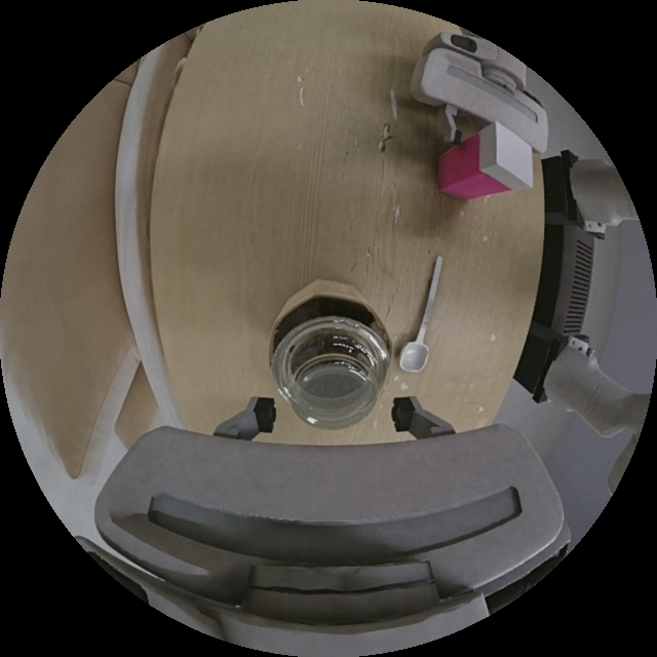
- the glass jar lid at (x=336, y=380) distance from viewpoint: 144 mm
- depth at point (x=217, y=348): 323 mm
- farther item, the pink container at (x=462, y=171) vs the white spoon at (x=411, y=356): The white spoon
- lens-to-point (x=525, y=273) distance: 292 mm
